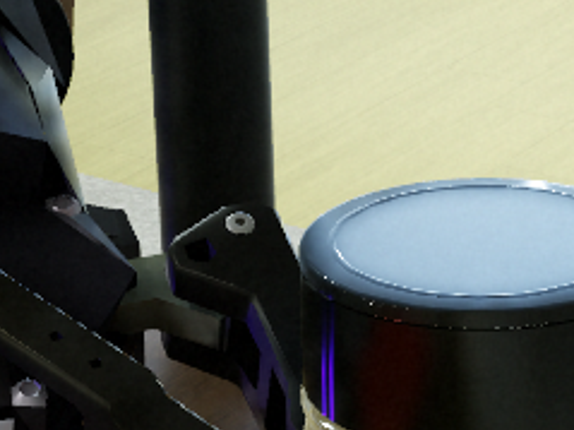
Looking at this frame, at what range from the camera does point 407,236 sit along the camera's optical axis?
0.379 metres

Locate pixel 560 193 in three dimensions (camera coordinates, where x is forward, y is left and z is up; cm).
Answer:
(39.4, -4.3, 0.3)

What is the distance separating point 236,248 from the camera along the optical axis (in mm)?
455

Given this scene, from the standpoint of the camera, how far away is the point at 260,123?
612 millimetres

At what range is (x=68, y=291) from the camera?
0.451 metres

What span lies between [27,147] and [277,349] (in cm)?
5.9

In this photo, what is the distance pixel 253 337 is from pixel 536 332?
4.17 inches

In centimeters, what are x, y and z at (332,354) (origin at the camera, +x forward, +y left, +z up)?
(36.8, -0.7, -2.0)

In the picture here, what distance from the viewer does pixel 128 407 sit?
1.399ft

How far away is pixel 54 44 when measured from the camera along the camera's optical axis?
502 mm

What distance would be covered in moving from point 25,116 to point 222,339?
54 mm

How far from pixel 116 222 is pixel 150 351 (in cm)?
7.9

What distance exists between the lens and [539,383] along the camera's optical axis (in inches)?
14.05

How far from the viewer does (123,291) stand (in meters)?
0.453

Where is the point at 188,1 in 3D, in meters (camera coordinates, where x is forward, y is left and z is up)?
(0.595, 0.023, 0.051)

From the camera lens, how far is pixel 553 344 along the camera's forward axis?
0.355 m
